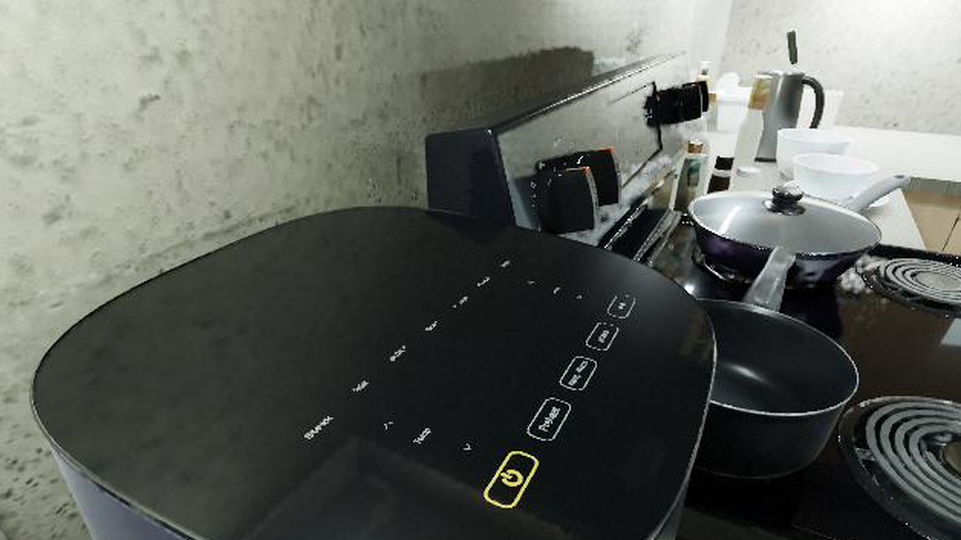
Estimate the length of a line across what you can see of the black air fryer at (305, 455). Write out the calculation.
Physical span ≈ 20.6 cm
Edges: (53, 455), (696, 455)
Apparent span = 696 - 53 = 643 px
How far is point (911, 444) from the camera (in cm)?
52.3
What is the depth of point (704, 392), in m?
0.219
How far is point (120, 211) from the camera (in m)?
0.285
